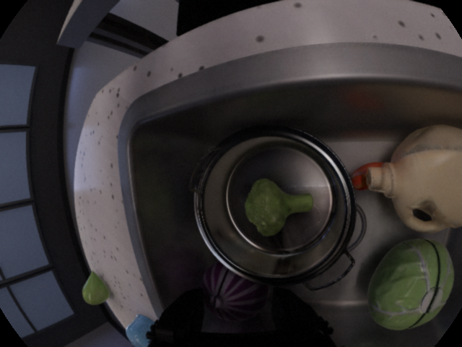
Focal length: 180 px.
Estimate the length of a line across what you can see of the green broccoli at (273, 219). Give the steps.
True size ≈ 2.9 cm
Edge pixels: (268, 236), (283, 191)
Size in the image = √((283 − 268)² + (236 − 191)²) = 47 px
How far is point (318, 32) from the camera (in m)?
0.047
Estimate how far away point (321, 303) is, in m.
0.116
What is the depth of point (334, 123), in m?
0.090
